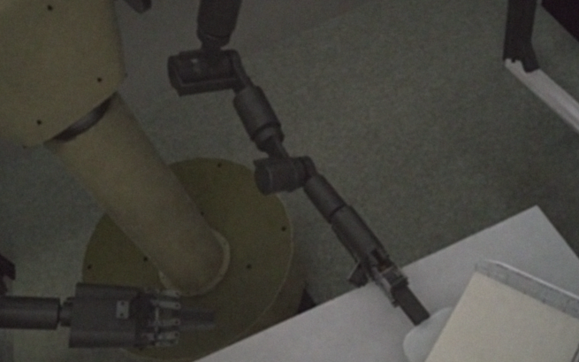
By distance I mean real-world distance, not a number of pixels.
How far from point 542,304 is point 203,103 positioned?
1750 mm

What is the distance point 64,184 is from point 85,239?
303 mm

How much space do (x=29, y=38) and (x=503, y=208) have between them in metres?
1.433

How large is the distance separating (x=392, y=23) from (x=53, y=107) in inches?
68.57

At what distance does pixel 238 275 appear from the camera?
1.411m

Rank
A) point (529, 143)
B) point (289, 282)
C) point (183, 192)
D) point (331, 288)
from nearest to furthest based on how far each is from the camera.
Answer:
point (183, 192)
point (289, 282)
point (331, 288)
point (529, 143)

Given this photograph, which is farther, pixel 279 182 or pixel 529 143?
pixel 529 143

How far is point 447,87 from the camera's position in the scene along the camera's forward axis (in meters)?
2.066

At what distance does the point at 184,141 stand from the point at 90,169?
1223 millimetres

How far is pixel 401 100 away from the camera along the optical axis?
2079 mm

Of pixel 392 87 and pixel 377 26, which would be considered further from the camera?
pixel 377 26

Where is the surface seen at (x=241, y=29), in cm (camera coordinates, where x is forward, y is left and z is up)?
(251.8, 21.1, 66.7)

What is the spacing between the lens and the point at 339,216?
953 mm

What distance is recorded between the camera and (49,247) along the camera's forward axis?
205.7 cm

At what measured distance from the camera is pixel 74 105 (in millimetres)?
863

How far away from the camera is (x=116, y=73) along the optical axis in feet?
2.906

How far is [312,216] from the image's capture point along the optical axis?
1.886m

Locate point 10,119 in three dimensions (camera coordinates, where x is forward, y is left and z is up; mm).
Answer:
(812, 402, 88)

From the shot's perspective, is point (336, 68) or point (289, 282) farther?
point (336, 68)

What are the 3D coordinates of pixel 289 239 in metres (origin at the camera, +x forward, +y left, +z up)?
(1.436, 0.000, -0.146)

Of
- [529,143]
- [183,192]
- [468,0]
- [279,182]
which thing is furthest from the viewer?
[468,0]

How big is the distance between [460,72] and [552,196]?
1.922 ft

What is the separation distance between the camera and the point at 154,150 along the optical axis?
43.24 inches
